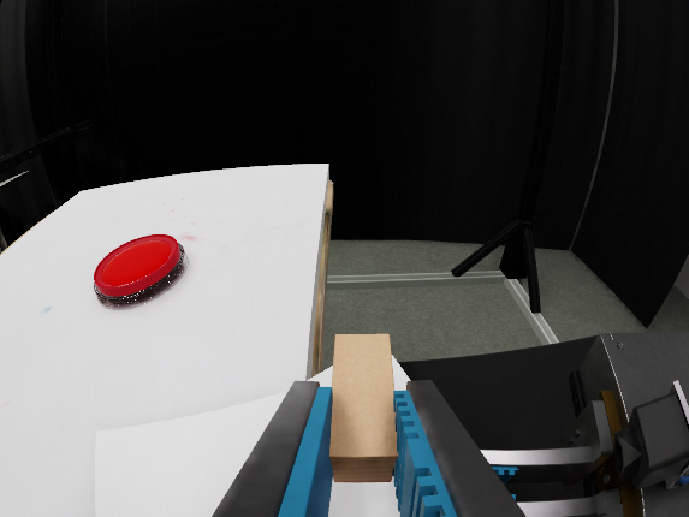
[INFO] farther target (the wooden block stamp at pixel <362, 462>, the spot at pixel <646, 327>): The spot at pixel <646, 327>.
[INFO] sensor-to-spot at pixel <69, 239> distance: 26.7 centimetres.
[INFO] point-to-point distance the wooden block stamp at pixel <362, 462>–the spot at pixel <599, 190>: 194.1 centimetres.
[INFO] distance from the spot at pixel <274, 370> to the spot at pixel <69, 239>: 34.0 centimetres.
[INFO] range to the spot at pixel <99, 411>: 10.5 centimetres.
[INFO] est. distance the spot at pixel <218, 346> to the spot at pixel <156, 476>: 7.7 centimetres.
